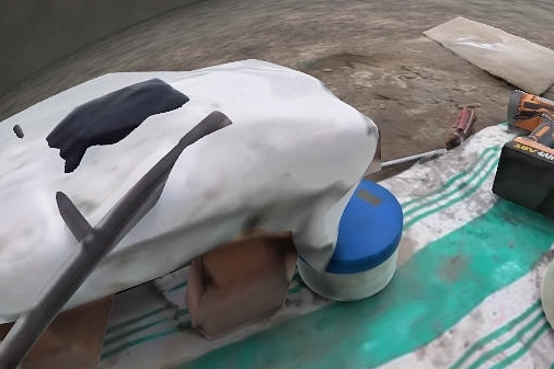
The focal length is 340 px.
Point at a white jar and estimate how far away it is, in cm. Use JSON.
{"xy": [346, 283], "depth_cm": 26.7}
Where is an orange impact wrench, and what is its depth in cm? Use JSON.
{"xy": [541, 170], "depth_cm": 29.4}
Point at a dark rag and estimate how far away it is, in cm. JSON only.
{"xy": [100, 119], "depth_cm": 21.6}
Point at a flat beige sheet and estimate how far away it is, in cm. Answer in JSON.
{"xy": [498, 56], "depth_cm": 64.7}
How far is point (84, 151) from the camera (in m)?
0.189
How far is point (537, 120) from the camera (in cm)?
40.2
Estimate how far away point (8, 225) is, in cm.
12.7
